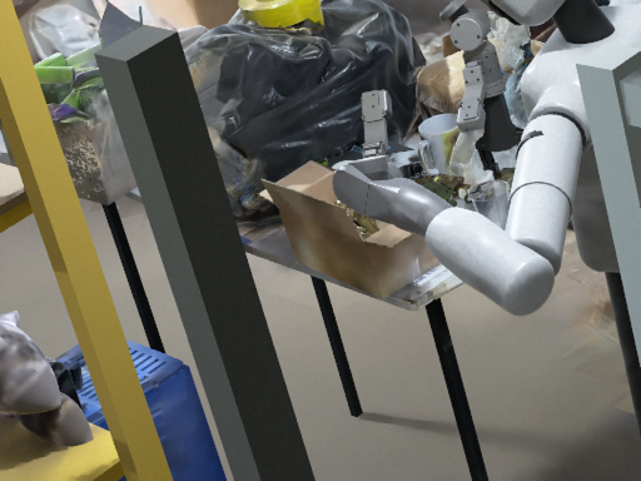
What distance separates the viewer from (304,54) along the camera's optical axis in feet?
12.48

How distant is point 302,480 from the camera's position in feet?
5.76

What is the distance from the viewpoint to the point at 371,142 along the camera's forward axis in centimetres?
319.5

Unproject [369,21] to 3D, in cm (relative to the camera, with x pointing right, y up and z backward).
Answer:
(9.1, 40.3, -395.5)

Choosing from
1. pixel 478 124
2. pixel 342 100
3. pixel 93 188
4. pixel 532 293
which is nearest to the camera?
pixel 532 293

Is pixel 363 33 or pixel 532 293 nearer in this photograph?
pixel 532 293

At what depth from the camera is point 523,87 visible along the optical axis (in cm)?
321.5

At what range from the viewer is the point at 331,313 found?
15.952 ft

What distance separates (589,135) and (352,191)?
1.183ft

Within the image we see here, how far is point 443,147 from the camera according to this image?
380.4cm

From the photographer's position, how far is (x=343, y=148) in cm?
384.3

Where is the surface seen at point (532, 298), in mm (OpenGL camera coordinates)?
(284, -78, -2866)

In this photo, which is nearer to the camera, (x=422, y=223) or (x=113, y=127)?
(x=422, y=223)

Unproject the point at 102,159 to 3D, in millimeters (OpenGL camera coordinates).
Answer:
(-414, 153, -4059)

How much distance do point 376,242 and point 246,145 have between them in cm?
42.1

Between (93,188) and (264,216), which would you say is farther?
(93,188)

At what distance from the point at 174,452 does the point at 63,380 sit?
3.658 ft

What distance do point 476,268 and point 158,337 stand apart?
174.5 centimetres

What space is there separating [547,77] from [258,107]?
0.72m

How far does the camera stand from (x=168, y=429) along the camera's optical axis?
4.28 meters

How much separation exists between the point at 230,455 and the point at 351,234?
5.720ft

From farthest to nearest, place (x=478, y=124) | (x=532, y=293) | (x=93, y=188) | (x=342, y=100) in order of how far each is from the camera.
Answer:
(x=93, y=188) > (x=342, y=100) > (x=478, y=124) > (x=532, y=293)

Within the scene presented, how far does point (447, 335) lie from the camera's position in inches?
140.60
